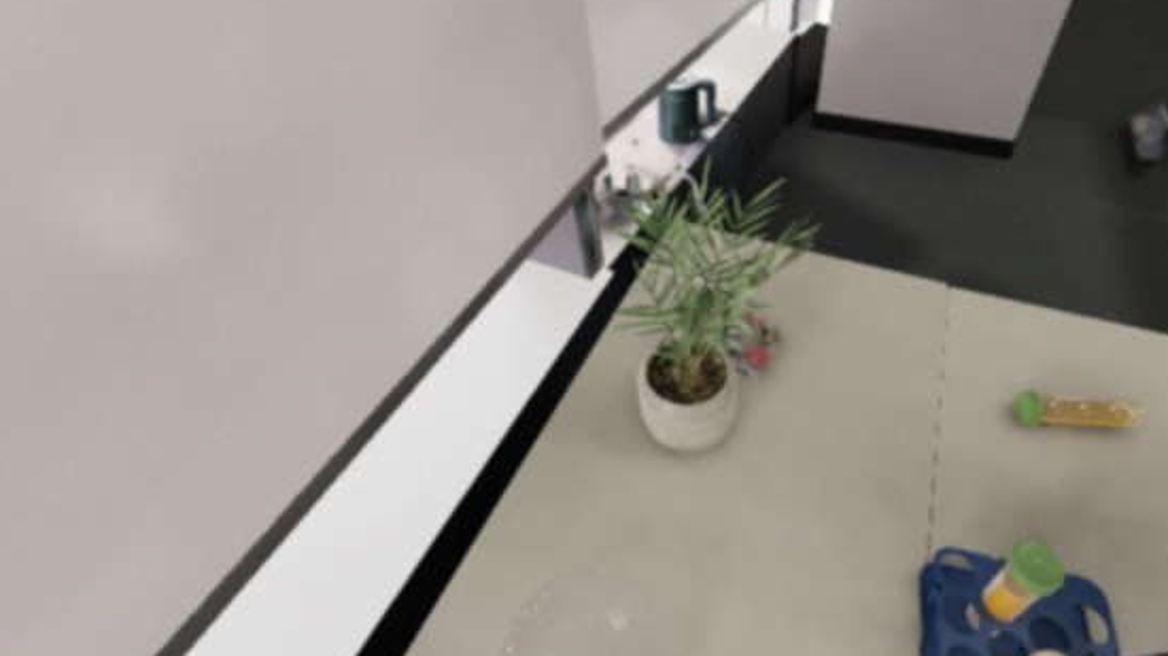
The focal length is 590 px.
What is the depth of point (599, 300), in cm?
135.1
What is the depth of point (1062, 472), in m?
0.599
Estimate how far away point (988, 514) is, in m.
0.571
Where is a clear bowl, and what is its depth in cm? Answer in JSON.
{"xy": [597, 640], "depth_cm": 50.4}
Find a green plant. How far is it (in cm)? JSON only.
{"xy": [670, 383], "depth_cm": 60.1}
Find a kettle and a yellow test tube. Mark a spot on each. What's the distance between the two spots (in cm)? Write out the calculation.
Kettle: at (680, 122), depth ≈ 171.5 cm
Yellow test tube: at (1073, 412), depth ≈ 62.0 cm
Gap across the image ≈ 71.2 cm
Depth gap = 171.5 - 62.0 = 109.5 cm
Distance = √(gap across the image² + depth gap²) = √(71.2² + 109.5²) = 130.6 cm
